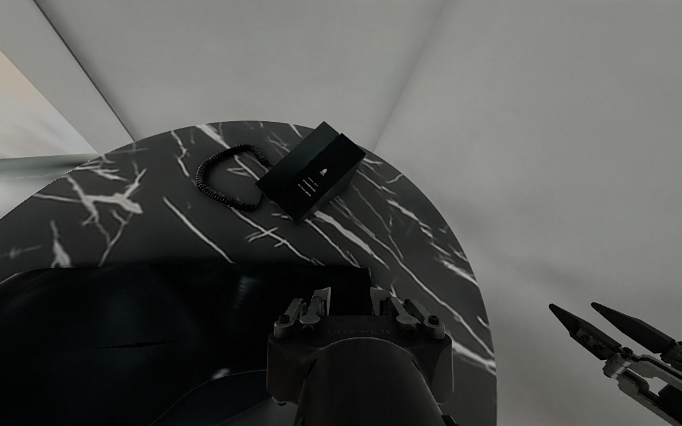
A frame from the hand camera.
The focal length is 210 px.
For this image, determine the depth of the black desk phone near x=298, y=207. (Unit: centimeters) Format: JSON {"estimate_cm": 39.1}
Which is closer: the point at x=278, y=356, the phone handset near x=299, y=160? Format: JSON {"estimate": "point at x=278, y=356"}
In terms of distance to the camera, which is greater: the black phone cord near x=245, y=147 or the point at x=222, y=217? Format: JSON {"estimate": "black phone cord near x=245, y=147"}
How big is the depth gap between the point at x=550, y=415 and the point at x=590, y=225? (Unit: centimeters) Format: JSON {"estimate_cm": 11.8}
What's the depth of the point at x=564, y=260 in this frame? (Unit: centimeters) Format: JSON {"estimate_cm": 47.7}
